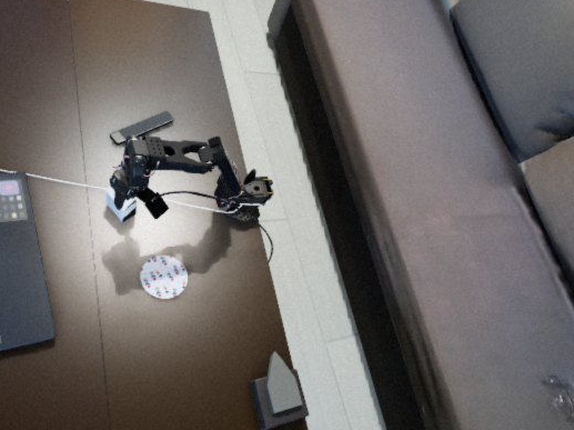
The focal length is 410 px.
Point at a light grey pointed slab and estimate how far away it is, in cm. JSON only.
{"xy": [282, 388], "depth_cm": 84.3}
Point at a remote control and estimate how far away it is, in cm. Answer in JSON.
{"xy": [138, 130], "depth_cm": 99.1}
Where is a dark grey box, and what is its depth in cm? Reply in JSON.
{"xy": [264, 406], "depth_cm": 82.9}
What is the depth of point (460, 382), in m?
1.063
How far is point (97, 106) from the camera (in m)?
0.989
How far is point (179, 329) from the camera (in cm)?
86.4
